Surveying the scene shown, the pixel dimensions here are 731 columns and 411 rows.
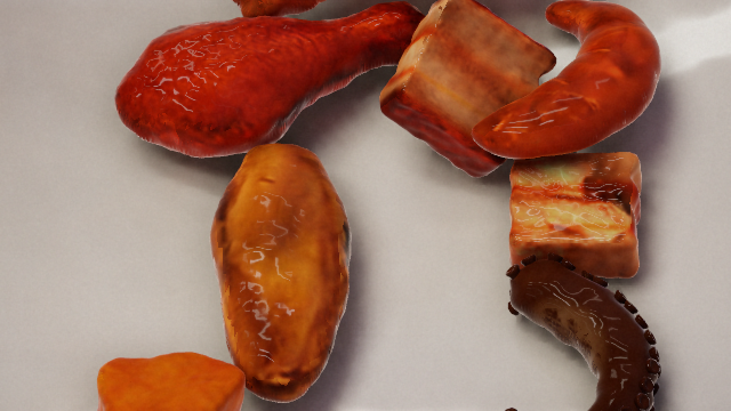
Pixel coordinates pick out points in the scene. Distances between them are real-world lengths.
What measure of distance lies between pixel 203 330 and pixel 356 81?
0.275 feet

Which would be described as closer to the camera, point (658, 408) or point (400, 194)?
point (658, 408)

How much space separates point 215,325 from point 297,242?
0.030 metres

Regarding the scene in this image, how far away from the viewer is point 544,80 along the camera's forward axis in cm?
69.7

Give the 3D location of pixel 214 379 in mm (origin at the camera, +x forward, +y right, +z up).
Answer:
(624, -34, -39)

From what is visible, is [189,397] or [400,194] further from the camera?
[400,194]

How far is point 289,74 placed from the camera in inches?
26.58

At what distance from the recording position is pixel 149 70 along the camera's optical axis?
675 mm

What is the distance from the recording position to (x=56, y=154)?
68.7 cm

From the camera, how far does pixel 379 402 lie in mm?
644

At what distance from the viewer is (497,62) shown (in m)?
0.676

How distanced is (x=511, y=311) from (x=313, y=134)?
77 millimetres

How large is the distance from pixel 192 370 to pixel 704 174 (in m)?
0.138

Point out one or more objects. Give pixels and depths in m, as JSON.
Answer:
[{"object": "red brown chicken drumstick", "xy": [260, 57], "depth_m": 0.673}, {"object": "golden brown oval food", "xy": [282, 297], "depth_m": 0.640}]

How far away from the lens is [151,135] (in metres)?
0.676

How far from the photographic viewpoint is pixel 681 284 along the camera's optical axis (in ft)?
2.149

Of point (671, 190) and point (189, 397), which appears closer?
point (189, 397)

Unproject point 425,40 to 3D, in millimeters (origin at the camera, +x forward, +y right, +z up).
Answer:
(670, 15, 40)
